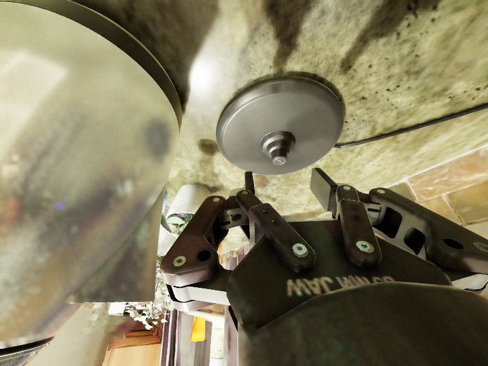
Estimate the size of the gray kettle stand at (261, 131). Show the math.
True span ≈ 14.9 cm
Endpoints: (218, 146), (341, 104)
Span in the image = sqrt((341 - 218)^2 + (146 - 104)^2) = 130 px
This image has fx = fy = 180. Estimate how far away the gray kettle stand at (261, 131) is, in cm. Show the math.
Distance = focal length * true span / span in the image = 180 * 14.9 / 130 = 20.6 cm
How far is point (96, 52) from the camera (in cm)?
11.3
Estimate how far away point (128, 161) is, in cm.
11.4
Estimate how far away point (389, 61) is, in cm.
16.8
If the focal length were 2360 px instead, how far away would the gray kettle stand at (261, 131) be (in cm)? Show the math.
Distance = focal length * true span / span in the image = 2360 * 14.9 / 130 = 270.5 cm
